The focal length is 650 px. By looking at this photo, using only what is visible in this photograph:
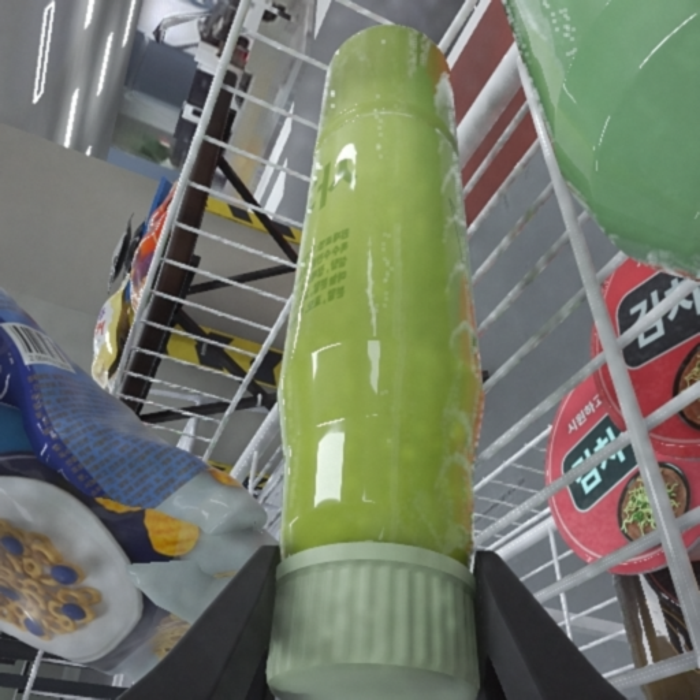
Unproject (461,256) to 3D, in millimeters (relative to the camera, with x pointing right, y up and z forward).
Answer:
(23, 20, 138)

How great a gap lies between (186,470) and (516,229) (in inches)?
7.36

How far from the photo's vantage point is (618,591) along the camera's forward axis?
0.41 metres

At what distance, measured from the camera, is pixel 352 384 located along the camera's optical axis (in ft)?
0.36

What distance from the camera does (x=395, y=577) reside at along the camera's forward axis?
0.09m

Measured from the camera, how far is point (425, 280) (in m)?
0.12

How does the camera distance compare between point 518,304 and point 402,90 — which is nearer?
point 402,90

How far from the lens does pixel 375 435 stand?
0.337 ft

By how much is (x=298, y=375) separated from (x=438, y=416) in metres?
0.03

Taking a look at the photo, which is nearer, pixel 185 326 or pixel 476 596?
pixel 476 596

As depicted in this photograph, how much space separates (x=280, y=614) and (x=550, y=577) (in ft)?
3.58

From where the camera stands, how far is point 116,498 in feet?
0.98

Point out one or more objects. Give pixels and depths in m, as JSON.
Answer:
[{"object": "white rack", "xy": [470, 126], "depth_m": 0.281}, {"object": "light green bottle", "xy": [416, 399], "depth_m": 0.107}, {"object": "pouch", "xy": [120, 253], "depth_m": 1.866}]

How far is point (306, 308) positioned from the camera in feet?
0.41

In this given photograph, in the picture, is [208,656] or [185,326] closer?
[208,656]

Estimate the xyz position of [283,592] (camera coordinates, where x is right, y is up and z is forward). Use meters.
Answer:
(-0.010, -0.036, 0.096)

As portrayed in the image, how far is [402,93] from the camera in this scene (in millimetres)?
167
